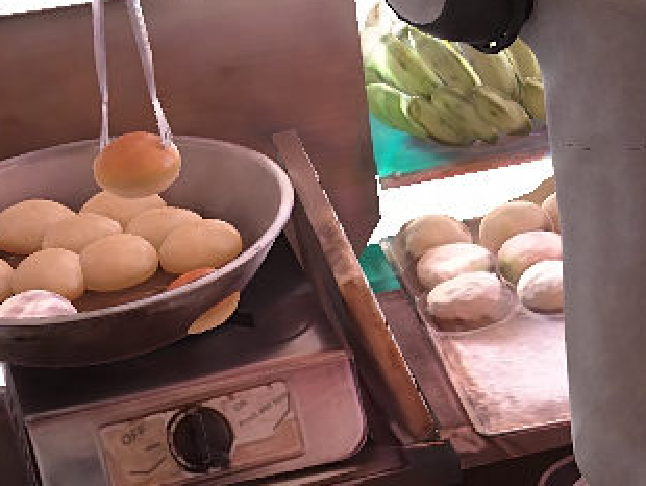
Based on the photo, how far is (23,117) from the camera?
287.0cm

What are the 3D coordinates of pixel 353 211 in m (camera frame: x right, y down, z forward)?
(0.030, -0.031, 2.935)

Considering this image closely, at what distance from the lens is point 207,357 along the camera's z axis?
8.620ft

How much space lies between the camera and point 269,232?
2.59m

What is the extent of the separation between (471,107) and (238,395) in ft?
1.58

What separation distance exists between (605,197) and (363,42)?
1.04 meters

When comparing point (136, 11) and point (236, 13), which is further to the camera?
point (236, 13)

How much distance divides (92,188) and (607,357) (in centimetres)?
98.5

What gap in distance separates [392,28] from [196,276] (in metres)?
0.50

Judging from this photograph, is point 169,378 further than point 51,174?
No

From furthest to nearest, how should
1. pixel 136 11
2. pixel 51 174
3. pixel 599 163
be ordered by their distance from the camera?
pixel 51 174, pixel 136 11, pixel 599 163

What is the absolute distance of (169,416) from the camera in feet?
8.44

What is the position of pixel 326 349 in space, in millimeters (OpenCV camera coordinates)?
(3, 94, 2614)

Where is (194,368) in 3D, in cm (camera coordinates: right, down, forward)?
(-11.3, 11.1, 261.3)

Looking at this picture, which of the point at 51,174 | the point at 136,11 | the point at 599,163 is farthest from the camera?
the point at 51,174

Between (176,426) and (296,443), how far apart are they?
0.11 metres

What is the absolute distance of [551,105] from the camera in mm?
1923

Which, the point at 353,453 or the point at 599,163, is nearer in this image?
the point at 599,163

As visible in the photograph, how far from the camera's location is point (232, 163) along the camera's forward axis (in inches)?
109.01

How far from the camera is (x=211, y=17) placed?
2845mm

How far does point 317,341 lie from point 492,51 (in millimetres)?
756

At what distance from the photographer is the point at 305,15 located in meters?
2.85

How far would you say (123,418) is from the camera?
256.7cm
